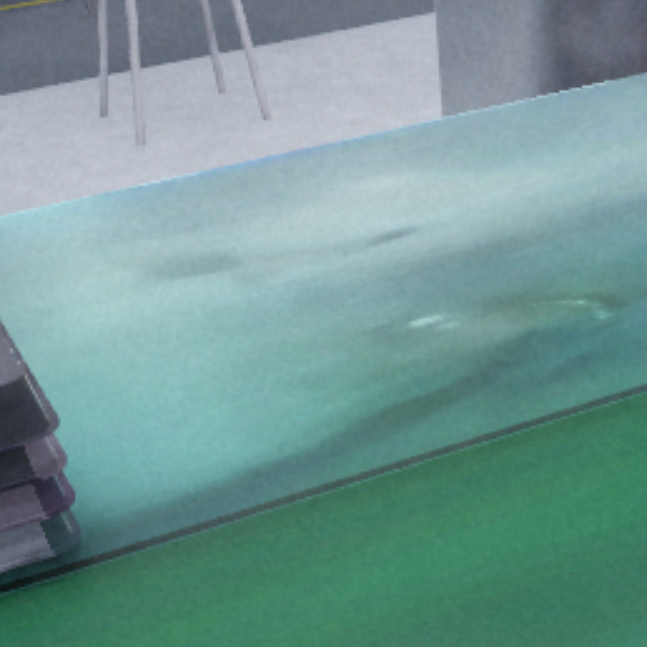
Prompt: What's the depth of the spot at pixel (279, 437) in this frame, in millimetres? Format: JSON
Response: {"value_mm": 468}

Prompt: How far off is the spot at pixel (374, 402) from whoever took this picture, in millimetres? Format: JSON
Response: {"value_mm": 485}

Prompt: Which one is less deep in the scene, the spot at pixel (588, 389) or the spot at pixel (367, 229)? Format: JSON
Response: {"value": "spot at pixel (588, 389)"}

